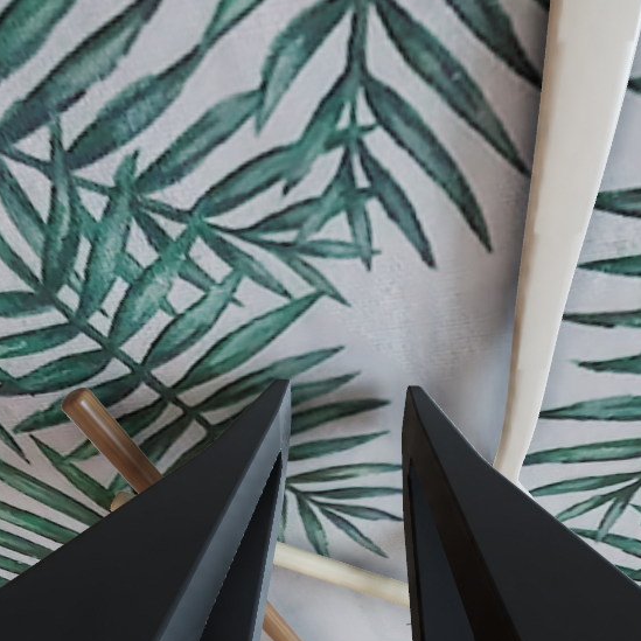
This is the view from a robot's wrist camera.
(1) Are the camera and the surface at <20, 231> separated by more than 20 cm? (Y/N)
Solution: N.
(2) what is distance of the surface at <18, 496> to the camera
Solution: 14.5 cm.
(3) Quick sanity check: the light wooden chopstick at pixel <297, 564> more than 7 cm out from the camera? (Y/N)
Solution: Y.
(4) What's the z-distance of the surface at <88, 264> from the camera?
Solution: 10.6 cm.
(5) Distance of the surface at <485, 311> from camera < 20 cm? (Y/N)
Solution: Y.
